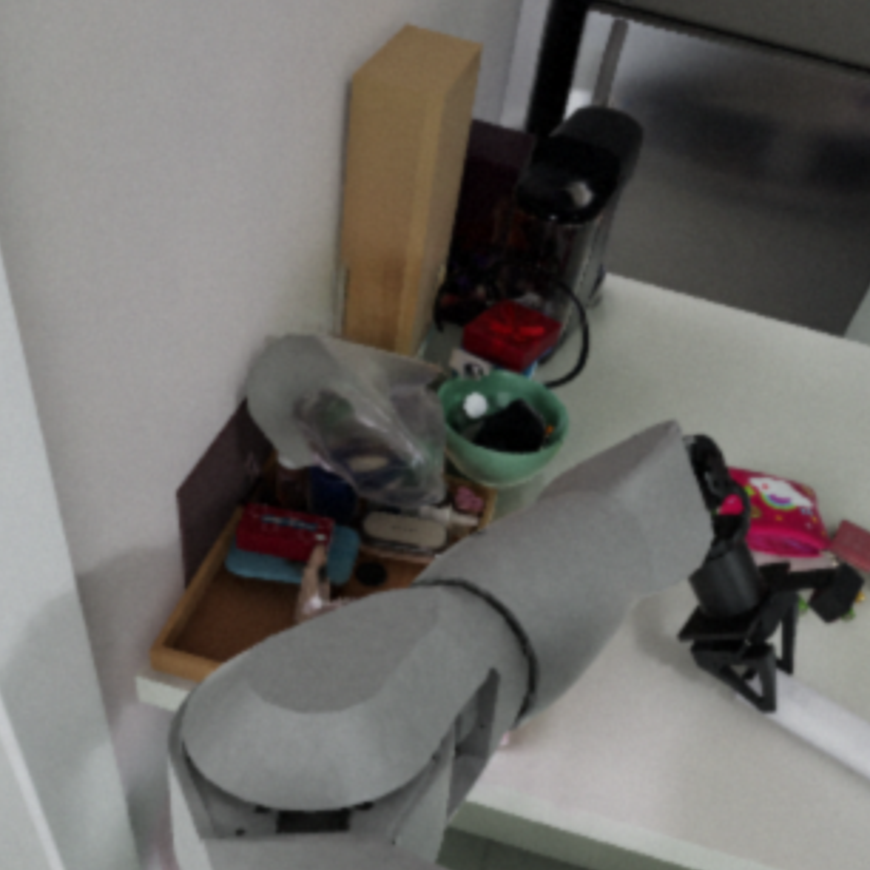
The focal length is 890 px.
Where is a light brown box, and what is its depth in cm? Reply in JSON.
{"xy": [393, 160], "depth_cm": 81.9}
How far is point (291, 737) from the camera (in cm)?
33.3
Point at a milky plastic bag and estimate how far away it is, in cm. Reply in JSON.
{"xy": [385, 422], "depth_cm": 73.1}
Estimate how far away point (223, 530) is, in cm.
78.5
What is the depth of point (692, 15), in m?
1.553
